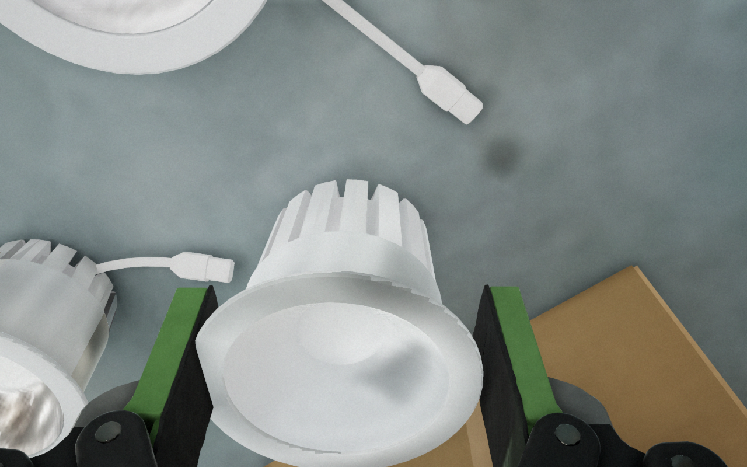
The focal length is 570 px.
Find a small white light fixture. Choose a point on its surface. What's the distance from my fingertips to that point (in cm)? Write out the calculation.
Where the fingertips would meet: pixel (349, 305), depth ~ 15.0 cm
Small white light fixture: pixel (289, 380), depth ~ 14.6 cm
Forward = object depth - fingertip depth = 14.6 - 15.0 = -0.4 cm
Right of the fingertips ~ -1.5 cm
Down from the fingertips ~ 1.9 cm
Total distance = sqrt(forward**2 + right**2 + down**2) = sqrt((-0.4)**2 + (-1.5)**2 + 1.9**2) = 2.5 cm
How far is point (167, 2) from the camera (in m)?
0.113
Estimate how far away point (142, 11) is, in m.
0.113
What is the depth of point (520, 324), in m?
0.127
